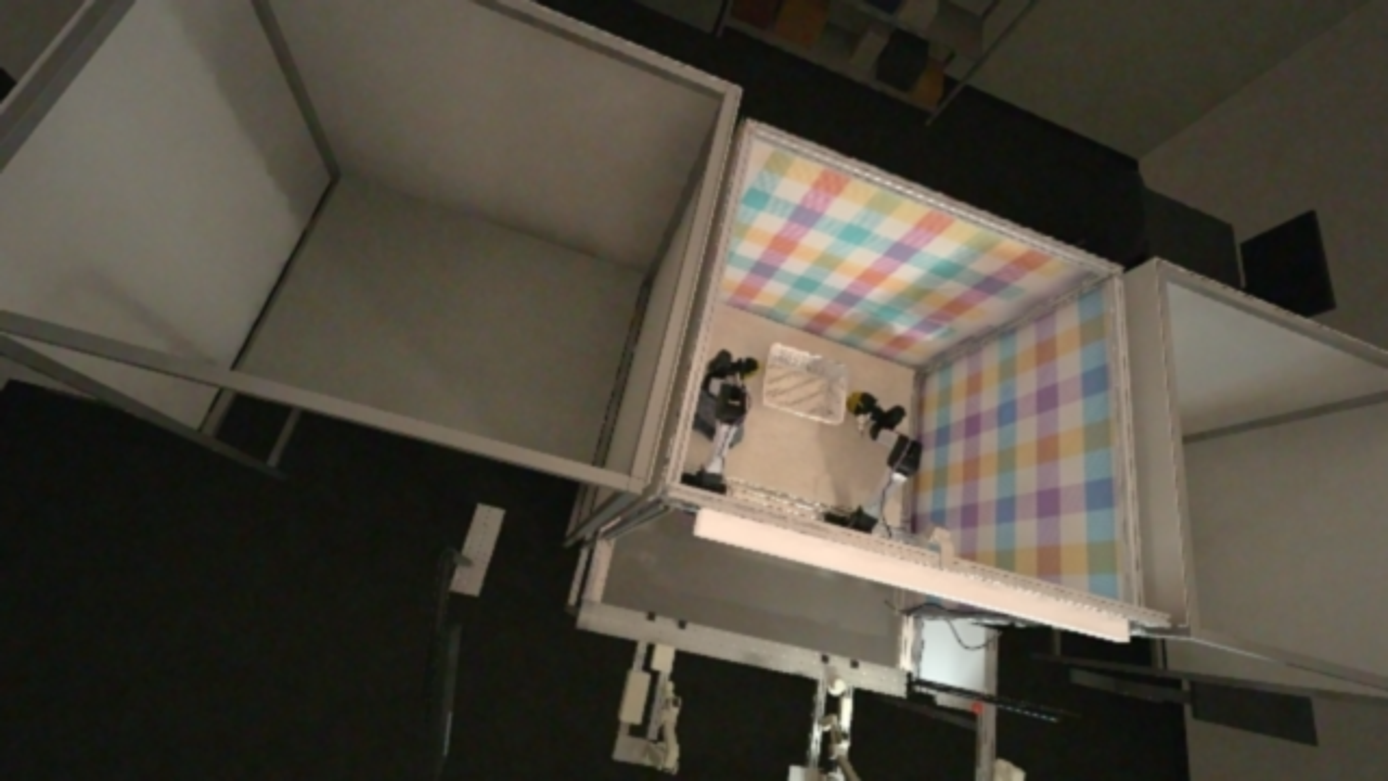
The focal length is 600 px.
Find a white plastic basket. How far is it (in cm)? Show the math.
Position in the image: (801, 406)
Endpoints: (763, 371), (845, 395)
Size in pixels = sqrt((845 - 763)**2 + (395 - 371)**2) = 85 px
Physical size ~ 34.1 cm
Depth = focal length * physical size / size in pixels = 600 * 34.1 / 85 = 240.7 cm
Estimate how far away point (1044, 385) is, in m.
1.990
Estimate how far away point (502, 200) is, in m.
2.173
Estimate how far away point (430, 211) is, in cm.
224.9
